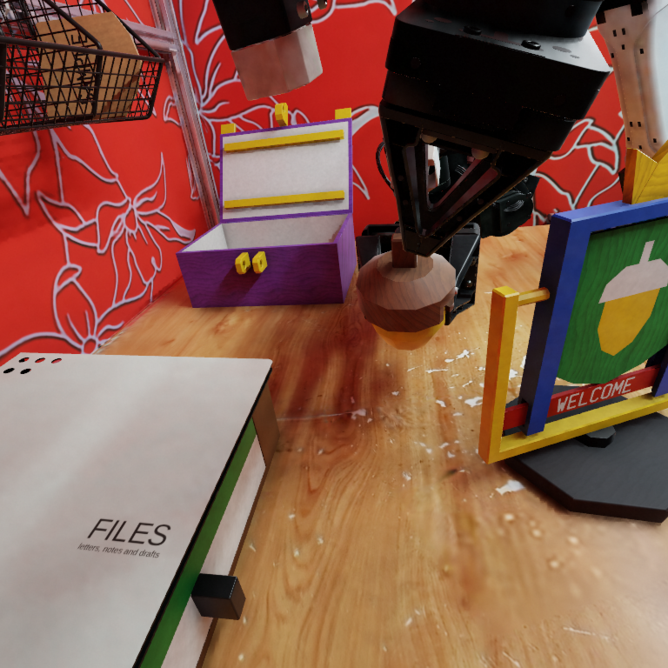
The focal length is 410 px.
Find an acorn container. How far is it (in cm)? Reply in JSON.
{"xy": [392, 304], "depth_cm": 26.3}
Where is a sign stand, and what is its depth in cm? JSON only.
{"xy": [637, 465], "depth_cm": 28.0}
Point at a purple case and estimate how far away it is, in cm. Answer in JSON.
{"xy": [312, 248], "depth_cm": 55.4}
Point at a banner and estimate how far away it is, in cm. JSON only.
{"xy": [569, 400], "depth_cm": 28.5}
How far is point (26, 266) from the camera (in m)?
0.481
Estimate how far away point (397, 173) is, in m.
0.183
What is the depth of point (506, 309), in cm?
22.3
